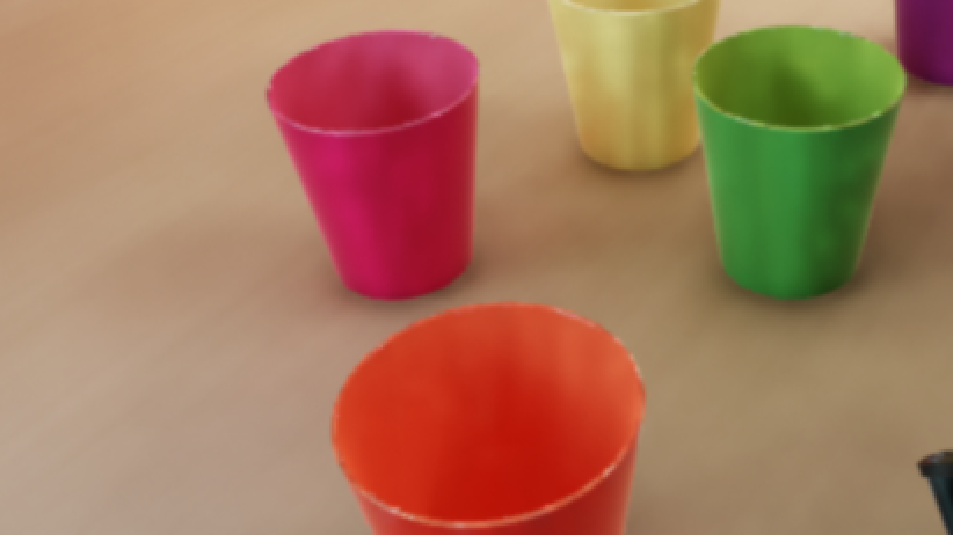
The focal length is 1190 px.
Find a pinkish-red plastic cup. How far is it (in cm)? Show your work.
Pixel: (404, 195)
Edge pixels: (373, 33), (373, 298)
Apparent size = 298 - 33 = 265 px
Physical size ≈ 10.0 cm
Distance = focal length · physical size / apparent size = 1190 · 10.0 / 265 = 44.9 cm
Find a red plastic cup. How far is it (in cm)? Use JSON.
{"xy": [462, 406], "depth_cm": 32.8}
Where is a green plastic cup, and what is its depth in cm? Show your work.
Pixel: (789, 200)
Edge pixels: (798, 25), (798, 298)
Apparent size = 298 - 25 = 273 px
Physical size ≈ 10.2 cm
Distance = focal length · physical size / apparent size = 1190 · 10.2 / 273 = 44.5 cm
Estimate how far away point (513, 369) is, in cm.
32.6
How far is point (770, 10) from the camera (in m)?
0.643
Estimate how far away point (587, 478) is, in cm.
33.2
